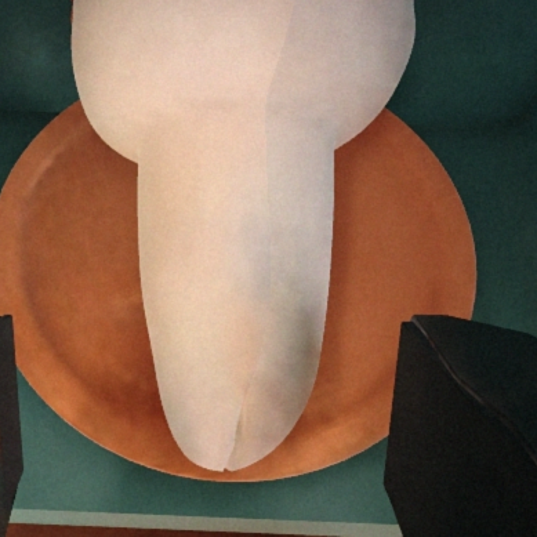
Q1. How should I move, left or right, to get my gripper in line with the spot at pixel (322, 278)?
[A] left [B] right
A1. B

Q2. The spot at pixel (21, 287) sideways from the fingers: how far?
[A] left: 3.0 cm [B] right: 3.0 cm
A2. A

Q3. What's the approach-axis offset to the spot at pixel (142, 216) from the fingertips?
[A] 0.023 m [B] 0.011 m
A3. A

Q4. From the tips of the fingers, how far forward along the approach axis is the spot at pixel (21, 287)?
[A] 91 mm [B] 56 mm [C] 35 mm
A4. C

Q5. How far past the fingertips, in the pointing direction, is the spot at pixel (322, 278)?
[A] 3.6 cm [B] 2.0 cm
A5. B

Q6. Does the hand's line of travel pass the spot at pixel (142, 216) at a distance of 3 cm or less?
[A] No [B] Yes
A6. B

